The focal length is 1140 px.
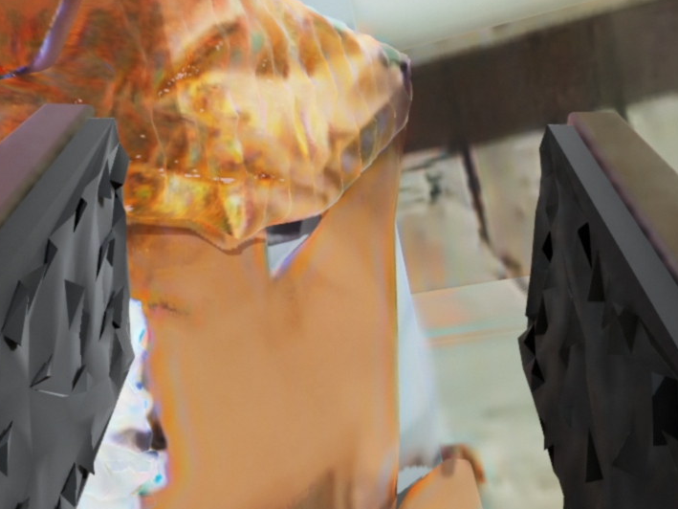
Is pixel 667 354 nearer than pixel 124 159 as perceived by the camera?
Yes

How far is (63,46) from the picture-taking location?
0.416 metres

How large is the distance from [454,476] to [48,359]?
0.610 metres

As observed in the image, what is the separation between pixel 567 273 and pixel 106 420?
3.6 cm

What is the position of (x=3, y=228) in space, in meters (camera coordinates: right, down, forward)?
(-0.020, -0.002, 0.068)

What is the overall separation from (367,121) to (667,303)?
558 mm

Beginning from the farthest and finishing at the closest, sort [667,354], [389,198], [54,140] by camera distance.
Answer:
[389,198], [54,140], [667,354]

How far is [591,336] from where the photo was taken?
71mm

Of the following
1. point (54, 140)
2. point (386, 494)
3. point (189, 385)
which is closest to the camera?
point (54, 140)

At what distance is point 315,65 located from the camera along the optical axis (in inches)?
22.47

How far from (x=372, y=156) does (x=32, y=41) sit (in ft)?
0.804

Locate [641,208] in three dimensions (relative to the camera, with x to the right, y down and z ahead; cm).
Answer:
(1.9, -0.3, 7.0)

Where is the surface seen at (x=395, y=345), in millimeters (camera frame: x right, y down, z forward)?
(32, 52, 644)

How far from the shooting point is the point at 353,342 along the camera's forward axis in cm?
60.4

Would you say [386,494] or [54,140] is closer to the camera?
[54,140]

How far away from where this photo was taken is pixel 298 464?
1.717 ft

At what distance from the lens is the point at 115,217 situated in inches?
3.54

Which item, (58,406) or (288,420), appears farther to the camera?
(288,420)

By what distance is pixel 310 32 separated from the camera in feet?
1.872

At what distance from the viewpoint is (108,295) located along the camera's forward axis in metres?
0.089

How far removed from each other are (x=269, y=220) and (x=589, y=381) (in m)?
0.453

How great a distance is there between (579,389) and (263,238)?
482 millimetres

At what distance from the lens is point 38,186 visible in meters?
0.075
